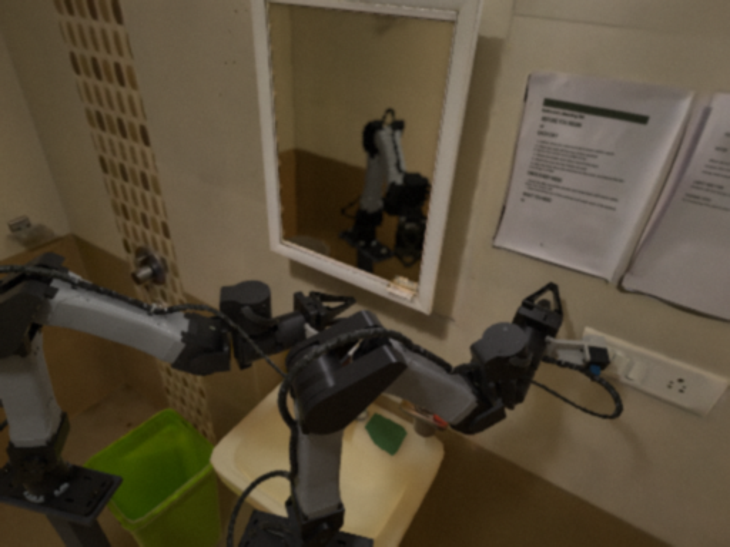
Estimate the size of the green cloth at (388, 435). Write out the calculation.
Physical size ≈ 10.2 cm
Edge pixels: (367, 422), (401, 444)
Size in pixels = √((401 - 367)² + (444 - 422)²) = 40 px
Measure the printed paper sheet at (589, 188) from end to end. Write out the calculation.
Physical size ≈ 29.0 cm
Edge pixels: (572, 269), (614, 79)
Size in pixels = √((614 - 572)² + (269 - 79)²) = 195 px
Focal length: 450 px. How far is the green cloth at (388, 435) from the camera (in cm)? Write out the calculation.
Distance = focal length × physical size / size in pixels = 450 × 10.2 / 40 = 114.8 cm
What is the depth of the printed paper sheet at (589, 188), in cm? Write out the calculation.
Distance = focal length × physical size / size in pixels = 450 × 29.0 / 195 = 66.9 cm
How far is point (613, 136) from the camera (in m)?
0.641
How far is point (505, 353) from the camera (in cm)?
58.8
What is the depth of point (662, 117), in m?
0.601
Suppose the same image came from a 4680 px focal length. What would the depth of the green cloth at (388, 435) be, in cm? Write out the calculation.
Distance = focal length × physical size / size in pixels = 4680 × 10.2 / 40 = 1193.4 cm
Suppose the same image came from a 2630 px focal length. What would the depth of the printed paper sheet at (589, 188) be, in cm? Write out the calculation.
Distance = focal length × physical size / size in pixels = 2630 × 29.0 / 195 = 391.1 cm
